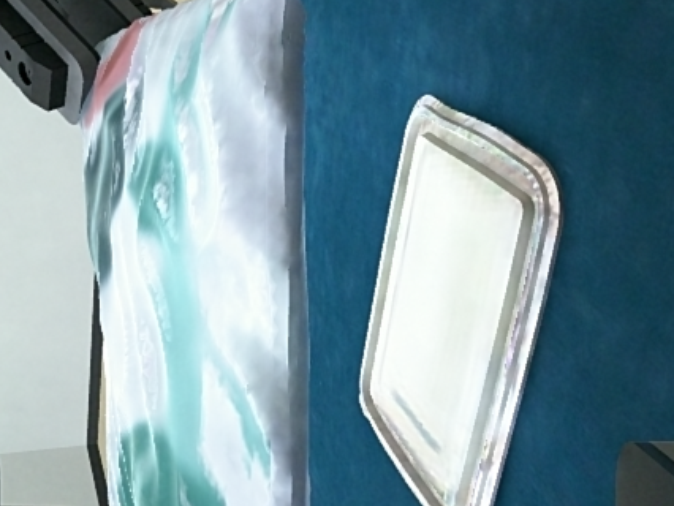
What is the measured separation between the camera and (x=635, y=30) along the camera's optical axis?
0.923 ft

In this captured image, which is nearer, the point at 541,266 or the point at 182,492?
the point at 182,492

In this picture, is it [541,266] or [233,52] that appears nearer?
[233,52]

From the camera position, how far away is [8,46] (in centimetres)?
22.9

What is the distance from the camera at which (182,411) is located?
152mm

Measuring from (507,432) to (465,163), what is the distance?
0.355ft

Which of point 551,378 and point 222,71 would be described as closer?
point 222,71

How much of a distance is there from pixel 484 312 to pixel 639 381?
0.083 meters

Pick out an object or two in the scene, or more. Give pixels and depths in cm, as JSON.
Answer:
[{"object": "beige lid", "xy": [431, 422], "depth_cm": 40.3}]

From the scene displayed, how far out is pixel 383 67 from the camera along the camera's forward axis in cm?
44.8

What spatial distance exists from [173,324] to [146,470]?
0.033 metres

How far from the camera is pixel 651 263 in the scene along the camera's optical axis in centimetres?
28.0

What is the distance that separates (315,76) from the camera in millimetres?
535

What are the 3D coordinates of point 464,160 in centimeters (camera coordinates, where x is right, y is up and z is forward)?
(5.3, 3.8, 37.0)

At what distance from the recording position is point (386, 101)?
44.6cm

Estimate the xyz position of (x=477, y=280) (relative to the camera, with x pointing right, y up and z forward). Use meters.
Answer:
(0.056, -0.011, 0.363)

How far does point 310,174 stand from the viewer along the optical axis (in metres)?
0.546

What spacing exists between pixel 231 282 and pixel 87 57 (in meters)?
0.110
